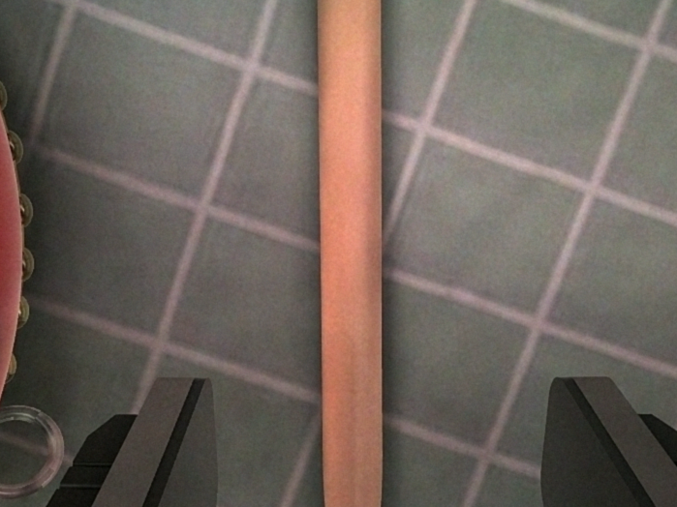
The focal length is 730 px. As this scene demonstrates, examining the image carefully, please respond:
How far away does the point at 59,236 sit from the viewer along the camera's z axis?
18.8cm

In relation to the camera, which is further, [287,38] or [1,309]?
[287,38]

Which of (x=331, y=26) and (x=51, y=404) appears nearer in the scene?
(x=331, y=26)

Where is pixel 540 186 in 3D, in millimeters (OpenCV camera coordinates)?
(52, -17, 187)

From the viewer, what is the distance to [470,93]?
185 mm

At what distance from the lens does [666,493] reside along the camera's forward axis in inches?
2.95

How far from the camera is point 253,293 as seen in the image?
19.1 centimetres

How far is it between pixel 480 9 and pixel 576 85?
0.101 feet

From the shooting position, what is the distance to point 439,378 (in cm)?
19.4

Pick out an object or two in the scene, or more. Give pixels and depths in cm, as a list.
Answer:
- wooden drumstick [340,143]: 17.2 cm

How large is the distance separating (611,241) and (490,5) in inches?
2.68

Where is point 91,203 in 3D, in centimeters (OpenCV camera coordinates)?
(-6.3, -1.3, 18.7)

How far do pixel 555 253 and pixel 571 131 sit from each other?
32mm

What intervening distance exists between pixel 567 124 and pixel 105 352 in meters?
0.133

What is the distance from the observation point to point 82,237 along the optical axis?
7.41 inches

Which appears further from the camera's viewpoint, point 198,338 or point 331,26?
point 198,338

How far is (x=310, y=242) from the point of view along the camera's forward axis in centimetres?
18.9

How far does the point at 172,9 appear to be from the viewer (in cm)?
18.2
